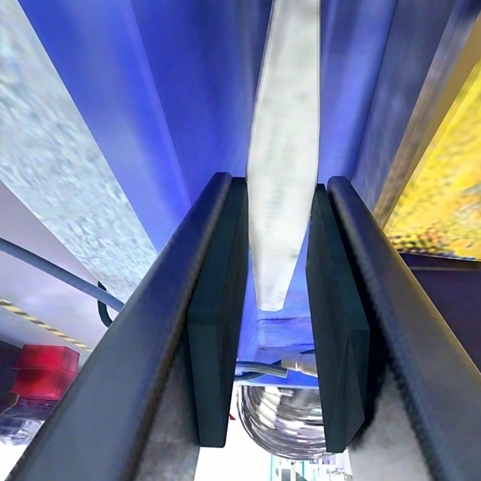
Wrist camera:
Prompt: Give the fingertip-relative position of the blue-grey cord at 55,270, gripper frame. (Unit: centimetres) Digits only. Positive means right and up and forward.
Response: -11.6, -7.1, 9.2

